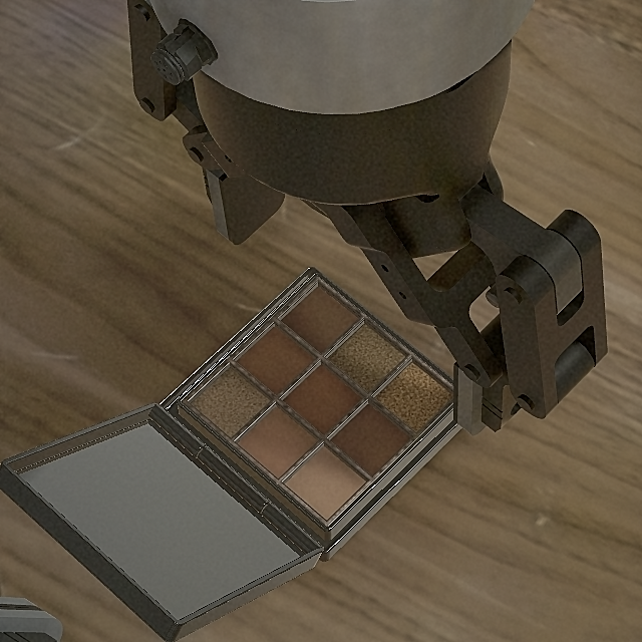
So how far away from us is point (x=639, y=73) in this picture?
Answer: 679 millimeters
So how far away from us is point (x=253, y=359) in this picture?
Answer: 625 millimeters
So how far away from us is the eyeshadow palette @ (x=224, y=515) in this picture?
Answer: 597 millimeters
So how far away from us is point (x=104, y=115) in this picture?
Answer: 678 millimeters
